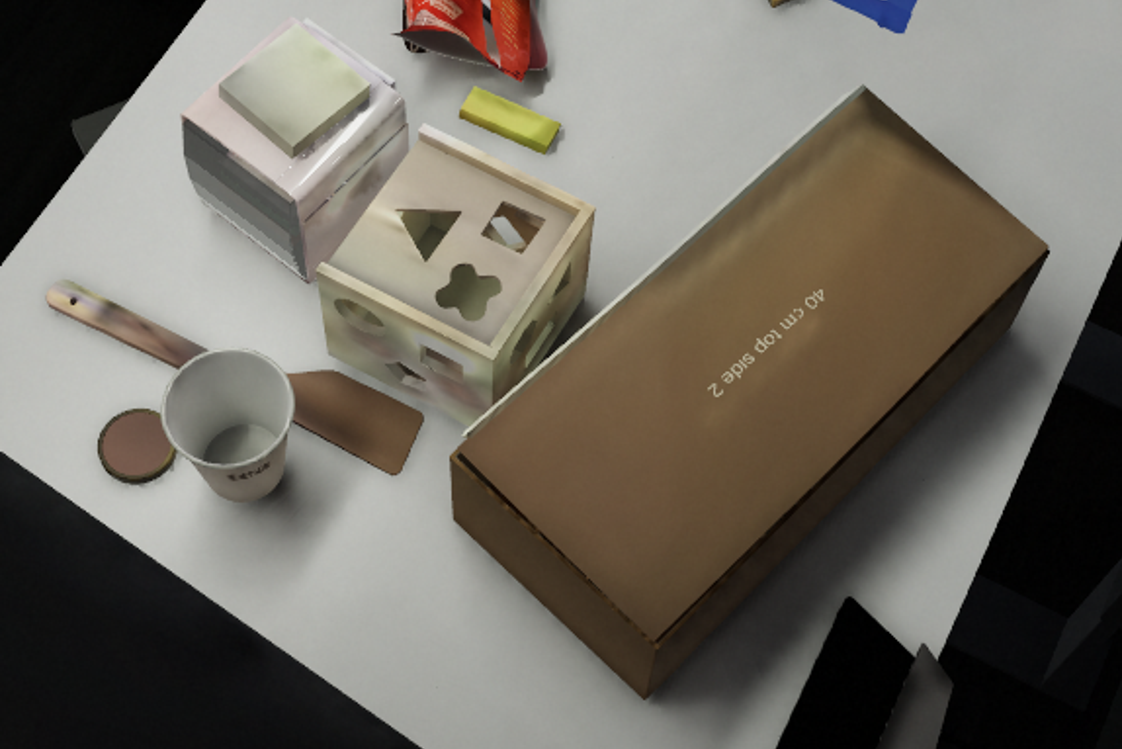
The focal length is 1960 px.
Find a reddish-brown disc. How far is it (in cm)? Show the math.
Location: (131, 458)
Endpoints: (119, 413), (150, 482)
Apparent size = √((150 − 119)² + (482 − 413)²) = 76 px
Actual size ≈ 5.8 cm
Distance = focal length × actual size / apparent size = 1960 × 5.8 / 76 = 149.6 cm
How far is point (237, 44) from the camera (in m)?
1.608
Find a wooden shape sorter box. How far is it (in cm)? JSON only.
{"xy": [438, 370], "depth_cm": 140.6}
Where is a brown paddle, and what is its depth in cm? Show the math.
Location: (346, 399)
Endpoints: (333, 443), (363, 383)
Apparent size = √((363 − 333)² + (443 − 383)²) = 67 px
Actual size ≈ 5.2 cm
Distance = focal length × actual size / apparent size = 1960 × 5.2 / 67 = 152.1 cm
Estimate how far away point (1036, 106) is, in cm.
163.4
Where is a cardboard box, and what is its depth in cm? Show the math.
Location: (651, 495)
Endpoints: (529, 592), (951, 161)
Apparent size = √((951 − 529)² + (592 − 161)²) = 603 px
Actual size ≈ 43.5 cm
Distance = focal length × actual size / apparent size = 1960 × 43.5 / 603 = 141.4 cm
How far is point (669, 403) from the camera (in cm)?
133.5
